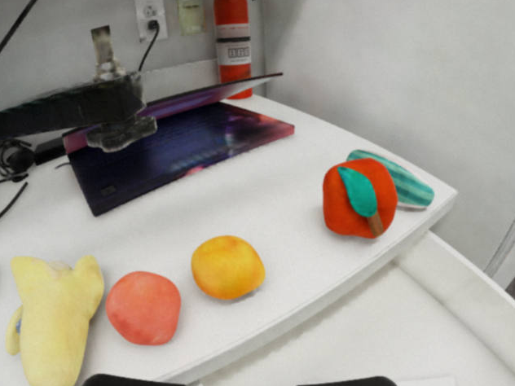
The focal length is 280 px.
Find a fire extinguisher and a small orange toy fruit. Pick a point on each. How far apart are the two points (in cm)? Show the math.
Fire extinguisher: at (226, 19), depth ≈ 52.7 cm
Small orange toy fruit: at (244, 271), depth ≈ 20.4 cm
Difference across the image ≈ 50.4 cm
Depth difference = 52.7 - 20.4 = 32.3 cm
Distance = √(difference across the image² + depth difference²) = √(50.4² + 32.3²) = 59.9 cm
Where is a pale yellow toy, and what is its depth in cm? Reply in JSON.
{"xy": [52, 335], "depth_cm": 14.7}
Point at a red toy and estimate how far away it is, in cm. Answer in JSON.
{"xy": [147, 320], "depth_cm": 17.2}
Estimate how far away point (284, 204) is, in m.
0.314
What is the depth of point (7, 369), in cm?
16.7
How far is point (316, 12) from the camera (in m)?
0.471
